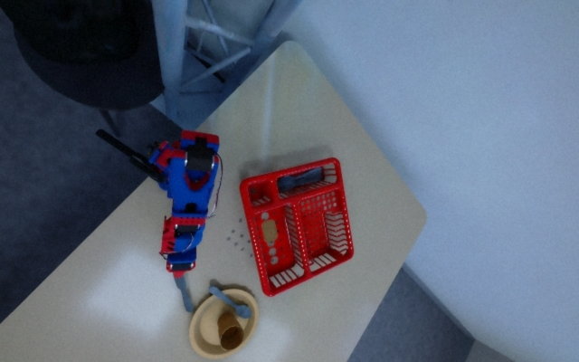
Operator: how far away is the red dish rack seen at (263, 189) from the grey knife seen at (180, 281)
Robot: In the real scene, the grey knife seen at (180, 281) and the red dish rack seen at (263, 189) are separated by 26.9 cm, point to point.
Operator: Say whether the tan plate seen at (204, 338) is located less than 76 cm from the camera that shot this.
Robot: Yes
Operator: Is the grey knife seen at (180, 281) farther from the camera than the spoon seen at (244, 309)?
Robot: No
